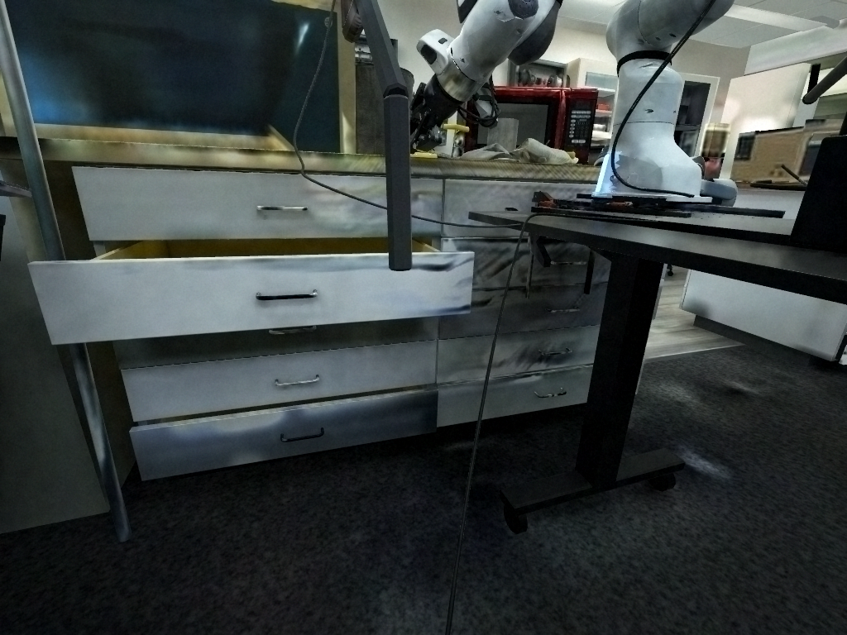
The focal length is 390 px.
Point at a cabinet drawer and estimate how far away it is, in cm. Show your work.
Position in the image: (264, 207)
Edge pixels: (229, 171), (229, 238)
Span in the image = 238 - 171 = 67 px
True span ~ 14.2 cm
Depth = focal length * true span / span in the image = 390 * 14.2 / 67 = 82.7 cm
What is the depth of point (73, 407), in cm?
90.0
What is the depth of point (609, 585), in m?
0.841
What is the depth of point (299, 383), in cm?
99.3
